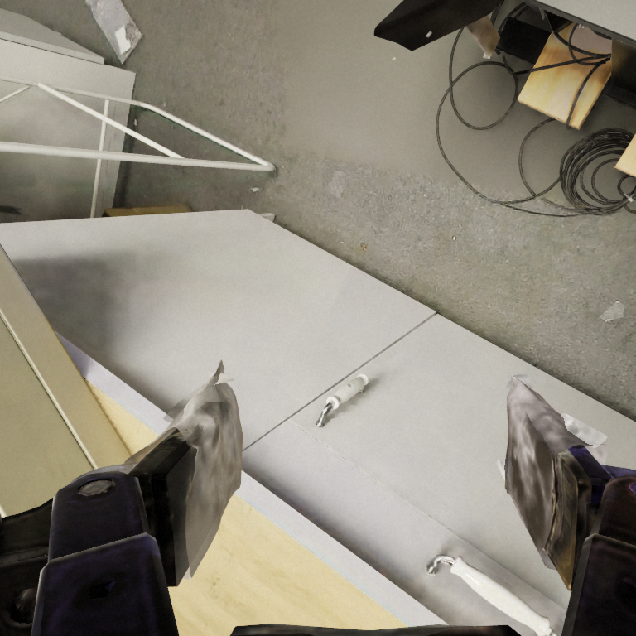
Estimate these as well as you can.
**How far does the hand have to reach forward to get level with the spot at pixel (333, 564)? Round it.**
26 cm

**Which side of the fingers is the spot at pixel (333, 564) on, and how far over? Round it.**
4 cm to the left

**Left or right of the gripper: the spot at pixel (280, 609)?**
left

